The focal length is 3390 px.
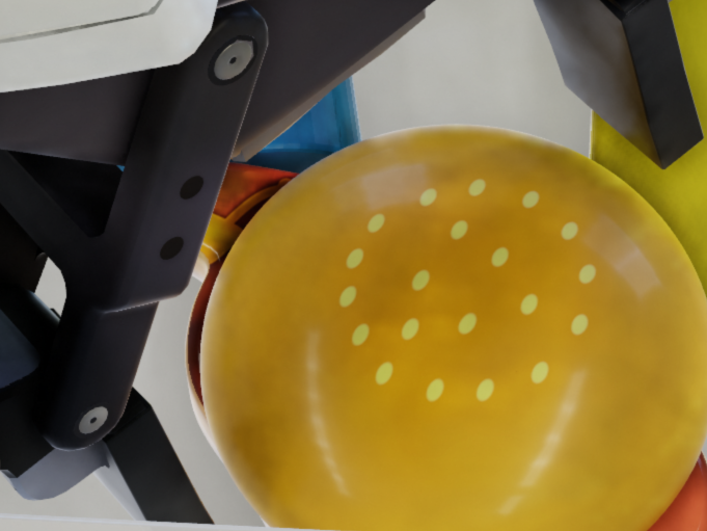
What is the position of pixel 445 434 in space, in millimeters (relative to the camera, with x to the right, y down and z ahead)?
(12, 23, 451)

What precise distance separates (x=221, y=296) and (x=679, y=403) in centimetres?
6.5

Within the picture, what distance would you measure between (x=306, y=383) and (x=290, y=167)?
0.048 metres

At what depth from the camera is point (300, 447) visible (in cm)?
45.5

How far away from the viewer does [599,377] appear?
17.94 inches

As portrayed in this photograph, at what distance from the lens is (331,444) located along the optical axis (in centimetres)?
45.4

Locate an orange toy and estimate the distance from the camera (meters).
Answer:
(433, 270), 0.460 meters

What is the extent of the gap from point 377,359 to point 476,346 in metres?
0.013

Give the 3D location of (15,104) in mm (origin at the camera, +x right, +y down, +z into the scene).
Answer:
(-37, -18, 374)

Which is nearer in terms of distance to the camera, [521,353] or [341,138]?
[521,353]

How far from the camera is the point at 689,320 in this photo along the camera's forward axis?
0.466 meters

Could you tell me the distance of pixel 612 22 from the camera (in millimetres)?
444

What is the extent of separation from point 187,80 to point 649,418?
0.343 ft

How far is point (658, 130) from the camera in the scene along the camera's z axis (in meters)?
0.462

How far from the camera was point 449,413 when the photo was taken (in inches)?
17.80

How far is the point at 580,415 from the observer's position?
0.454m

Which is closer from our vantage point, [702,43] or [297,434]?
[297,434]

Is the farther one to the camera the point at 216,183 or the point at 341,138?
the point at 341,138
